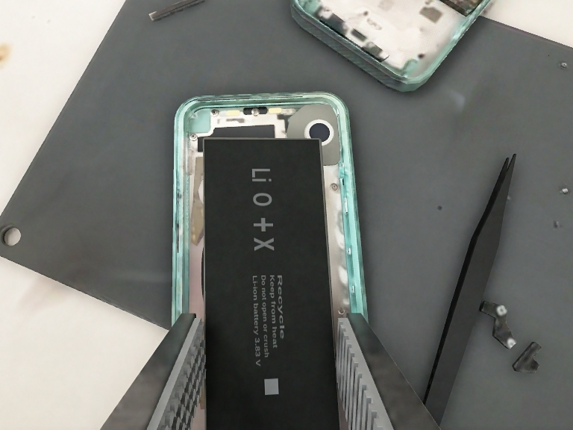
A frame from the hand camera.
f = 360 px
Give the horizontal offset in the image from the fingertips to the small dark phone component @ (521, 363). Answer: The off-center distance of the small dark phone component @ (521, 363) from the gripper centerline is 9.6 centimeters right.
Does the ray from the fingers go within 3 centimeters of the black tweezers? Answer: No.
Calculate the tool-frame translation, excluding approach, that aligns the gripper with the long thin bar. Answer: The in-plane displacement between the gripper axis and the long thin bar amounts to 5.5 centimeters left and 12.2 centimeters up.
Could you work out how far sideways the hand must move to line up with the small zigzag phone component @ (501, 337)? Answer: The lateral move that lines the hand up with the small zigzag phone component @ (501, 337) is 9.0 centimeters right.
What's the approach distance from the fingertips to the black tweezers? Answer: The gripper's remaining advance to be level with the black tweezers is 1.4 centimeters.
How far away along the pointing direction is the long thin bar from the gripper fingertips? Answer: The gripper's remaining advance to be level with the long thin bar is 8.1 centimeters.
